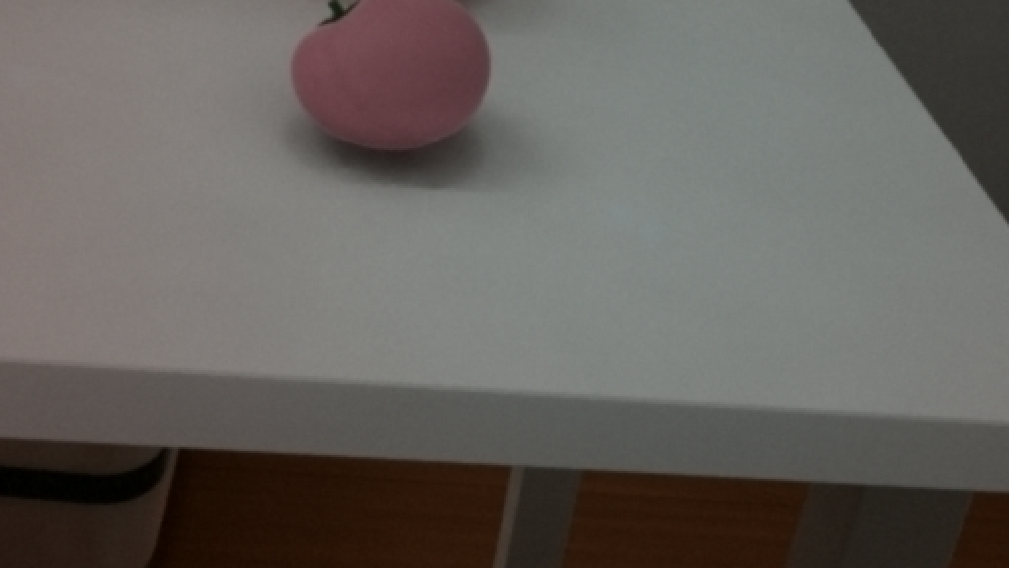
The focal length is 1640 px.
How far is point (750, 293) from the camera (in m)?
0.503
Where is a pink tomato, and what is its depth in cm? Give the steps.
Pixel: (384, 64)
Edges: (290, 67), (490, 67)
Apparent size = 490 - 290 = 200 px
Physical size: about 6.5 cm
Depth = focal length * physical size / apparent size = 1640 * 6.5 / 200 = 53.3 cm
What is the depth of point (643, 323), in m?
0.476
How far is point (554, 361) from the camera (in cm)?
45.0
